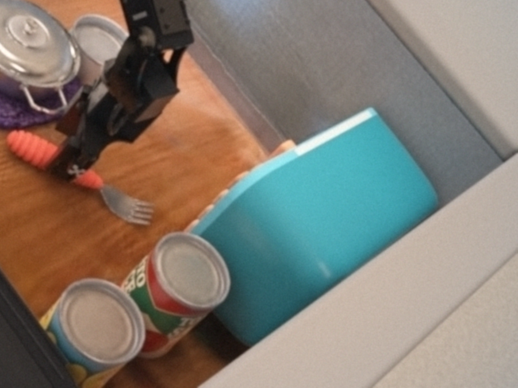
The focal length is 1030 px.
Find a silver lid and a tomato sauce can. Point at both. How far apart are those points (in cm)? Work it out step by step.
Silver lid: pixel (38, 37), depth ~ 89.8 cm
Tomato sauce can: pixel (187, 286), depth ~ 77.5 cm
Offset across the image ~ 24.3 cm
Depth offset = 89.8 - 77.5 = 12.3 cm
Distance = sqrt(offset across the image**2 + depth offset**2) = sqrt(24.3**2 + 12.3**2) = 27.2 cm
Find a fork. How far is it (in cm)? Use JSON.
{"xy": [123, 203], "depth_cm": 89.9}
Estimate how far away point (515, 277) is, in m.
2.552
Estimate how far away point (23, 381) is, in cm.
69.2
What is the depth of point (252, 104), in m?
1.050
